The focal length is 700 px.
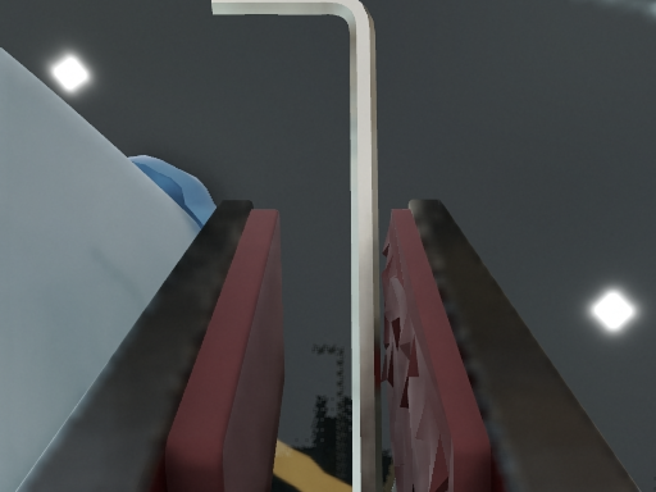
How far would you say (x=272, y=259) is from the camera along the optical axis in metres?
0.067

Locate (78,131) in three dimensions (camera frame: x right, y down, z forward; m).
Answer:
(-0.062, -0.028, 0.174)

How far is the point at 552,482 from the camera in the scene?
0.108ft

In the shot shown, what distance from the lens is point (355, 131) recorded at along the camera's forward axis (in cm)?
8.9

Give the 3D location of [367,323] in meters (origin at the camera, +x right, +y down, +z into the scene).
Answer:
(0.005, 0.009, 0.082)

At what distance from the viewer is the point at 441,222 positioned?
6.9 cm

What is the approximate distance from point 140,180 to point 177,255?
0.111 ft

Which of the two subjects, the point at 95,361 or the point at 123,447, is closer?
the point at 123,447

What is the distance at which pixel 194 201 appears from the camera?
0.277 m

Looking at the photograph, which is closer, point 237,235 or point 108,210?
point 237,235

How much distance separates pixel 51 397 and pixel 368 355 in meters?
0.079

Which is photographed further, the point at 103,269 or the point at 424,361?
the point at 103,269

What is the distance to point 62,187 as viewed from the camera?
6.18 inches

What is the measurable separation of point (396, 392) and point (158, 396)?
32 millimetres

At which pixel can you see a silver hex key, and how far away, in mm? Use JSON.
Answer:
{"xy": [361, 279], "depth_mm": 84}

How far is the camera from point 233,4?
93mm

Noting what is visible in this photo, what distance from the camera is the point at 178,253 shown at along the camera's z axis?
0.244 meters

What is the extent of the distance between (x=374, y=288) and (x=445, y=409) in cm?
4.4
